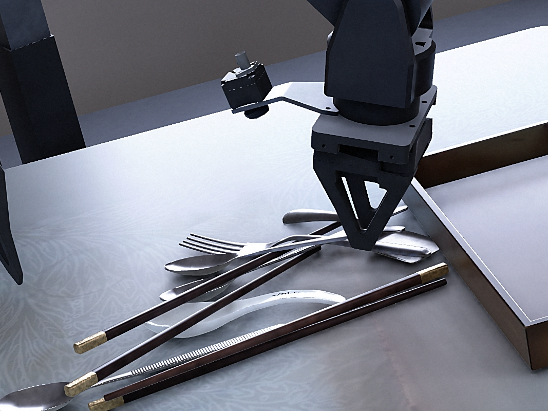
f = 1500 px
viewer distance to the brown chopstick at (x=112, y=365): 0.94 meters
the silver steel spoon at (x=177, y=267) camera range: 1.10 meters
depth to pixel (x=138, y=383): 0.94 meters
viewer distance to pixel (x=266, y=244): 1.11 meters
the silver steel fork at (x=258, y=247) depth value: 1.11 meters
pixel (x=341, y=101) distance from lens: 0.98 meters
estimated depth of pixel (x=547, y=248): 1.00 meters
